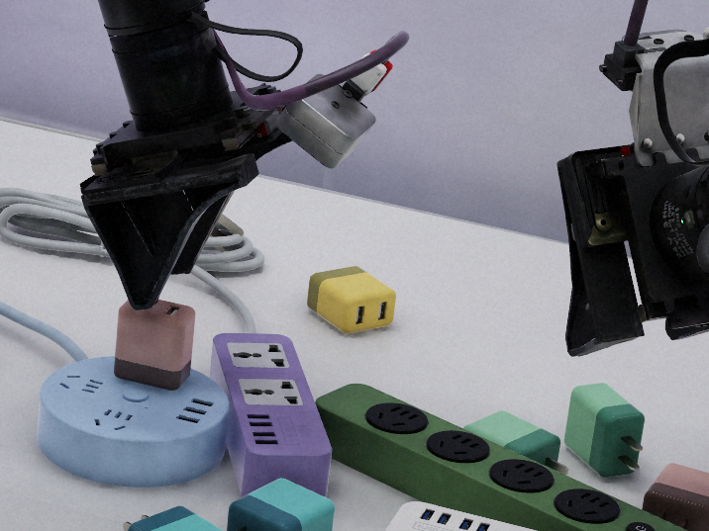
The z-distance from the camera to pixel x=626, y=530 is 4.6 ft.
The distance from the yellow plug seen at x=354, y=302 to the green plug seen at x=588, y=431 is 0.7 ft.
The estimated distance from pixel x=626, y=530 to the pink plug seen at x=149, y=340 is 1.0 ft.
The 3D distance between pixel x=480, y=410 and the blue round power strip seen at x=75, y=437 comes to 0.9 ft.
